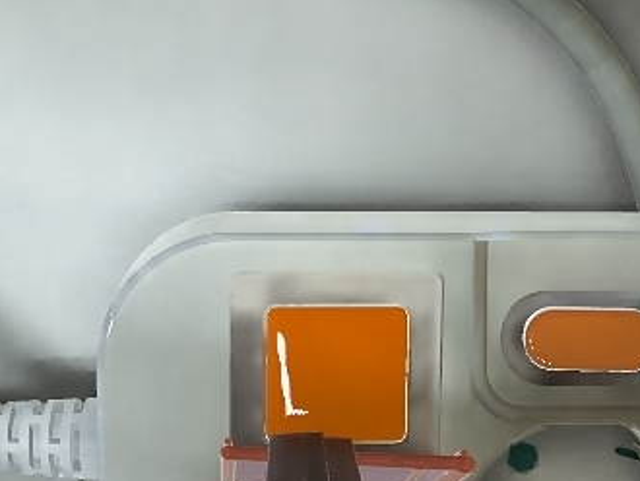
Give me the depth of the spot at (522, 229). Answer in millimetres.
181
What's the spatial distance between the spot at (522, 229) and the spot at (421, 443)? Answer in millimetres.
36
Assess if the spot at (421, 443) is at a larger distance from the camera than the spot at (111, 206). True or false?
False
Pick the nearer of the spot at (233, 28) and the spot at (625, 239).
spot at (625, 239)
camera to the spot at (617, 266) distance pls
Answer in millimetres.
180
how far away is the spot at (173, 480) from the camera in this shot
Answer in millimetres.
175
